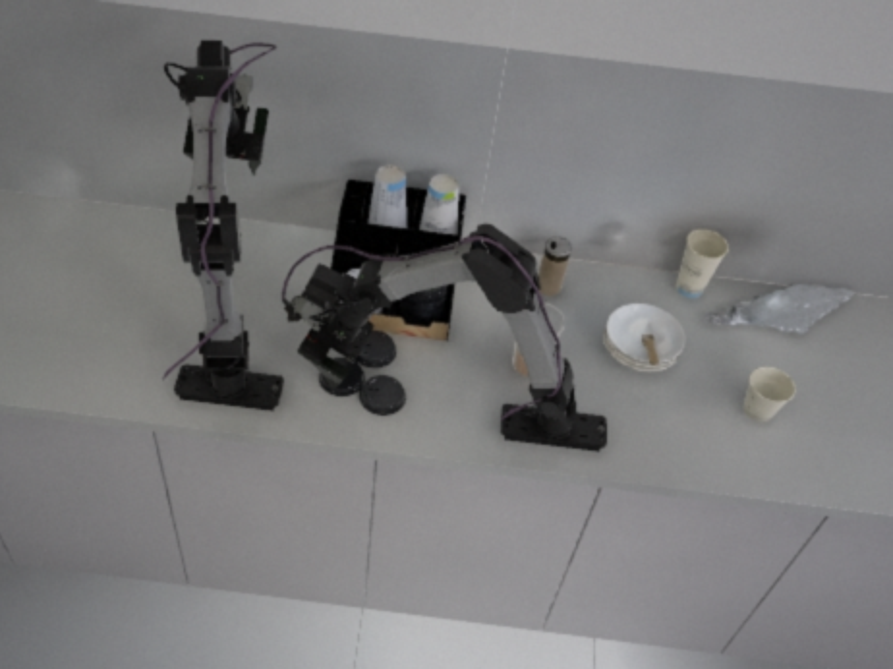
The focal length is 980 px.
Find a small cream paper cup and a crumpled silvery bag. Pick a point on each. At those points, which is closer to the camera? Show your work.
Small cream paper cup: pixel (758, 395), depth ≈ 185.3 cm
Crumpled silvery bag: pixel (774, 310), depth ≈ 209.3 cm
Comparison: 185.3 < 209.3
Closer to the camera: small cream paper cup
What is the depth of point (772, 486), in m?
1.82
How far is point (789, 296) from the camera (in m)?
2.12
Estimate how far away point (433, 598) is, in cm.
244.6
